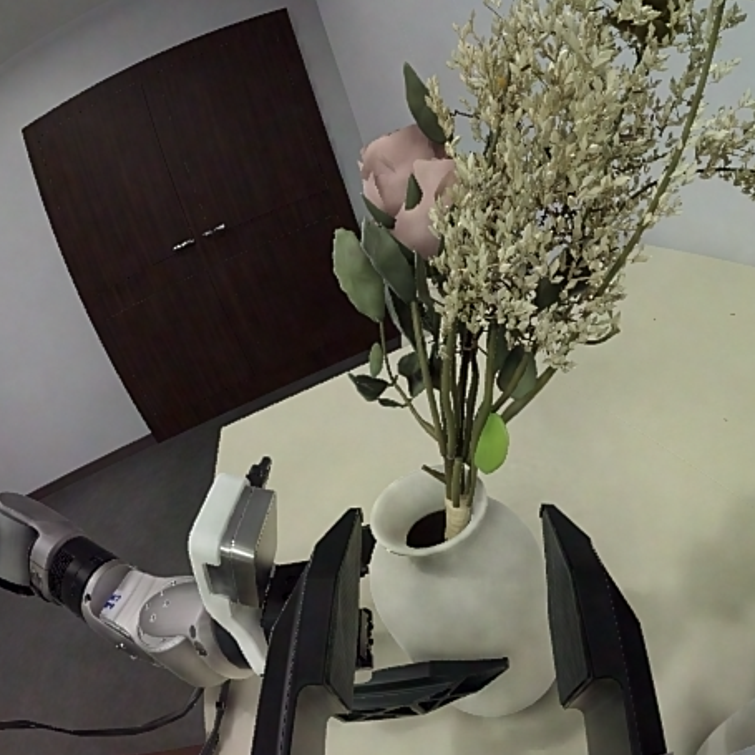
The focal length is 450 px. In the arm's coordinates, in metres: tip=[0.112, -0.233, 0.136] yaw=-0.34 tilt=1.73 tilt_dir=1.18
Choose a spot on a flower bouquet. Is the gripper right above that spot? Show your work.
Flower bouquet: pixel (425, 224)
Going straight down, the gripper lands at: (495, 628)
Error right in the image: about 0.013 m (measured in the arm's xy plane; from this camera angle, the point appears left of the landing spot)
Error up in the image: about 0.060 m
Image right, in the arm's axes = (cos(yaw), sin(yaw)) = (cos(-0.34), sin(-0.34)) = (0.943, -0.333)
Image up, in the arm's axes = (-sin(yaw), cos(yaw)) = (0.333, 0.943)
Move = error right * image right + error up * image up = 0.013 * (0.943, -0.333) + 0.060 * (0.333, 0.943) = (0.032, 0.052) m
Target = tip + move = (0.112, -0.233) + (0.032, 0.052) = (0.144, -0.181) m
Distance to move = sqrt(0.032^2 + 0.052^2) = 0.061 m
Lined up (within 0.02 m)? 0.061 >= 0.02, so no
